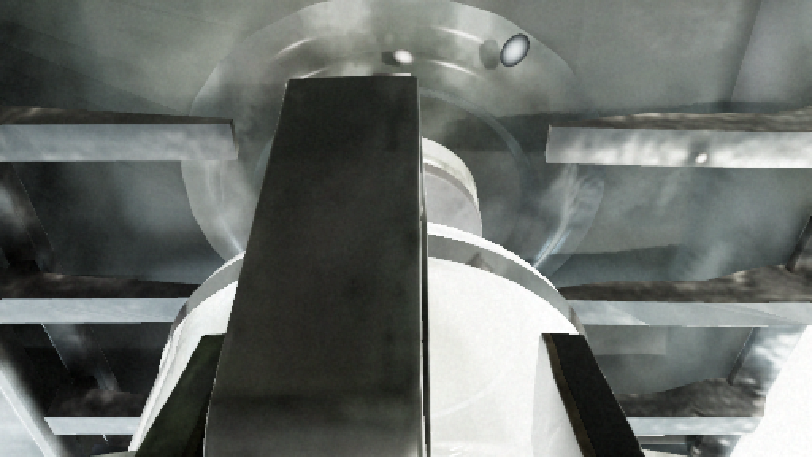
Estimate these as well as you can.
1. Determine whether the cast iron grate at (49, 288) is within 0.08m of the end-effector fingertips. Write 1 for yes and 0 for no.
0
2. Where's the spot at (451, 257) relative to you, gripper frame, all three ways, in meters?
Right by 0.012m; up by 0.000m; forward by 0.051m.
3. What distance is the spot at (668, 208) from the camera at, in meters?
0.250m.
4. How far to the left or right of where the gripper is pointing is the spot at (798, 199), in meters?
Right by 0.121m.
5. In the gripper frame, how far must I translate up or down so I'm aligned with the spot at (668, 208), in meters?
Down by 0.017m.
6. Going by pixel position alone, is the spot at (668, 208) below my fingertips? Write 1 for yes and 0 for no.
0.
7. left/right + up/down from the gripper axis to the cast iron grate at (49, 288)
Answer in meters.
Left by 0.104m; down by 0.027m.
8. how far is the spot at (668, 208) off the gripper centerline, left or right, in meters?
Right by 0.095m.
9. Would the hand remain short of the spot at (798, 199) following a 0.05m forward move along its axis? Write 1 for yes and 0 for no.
1
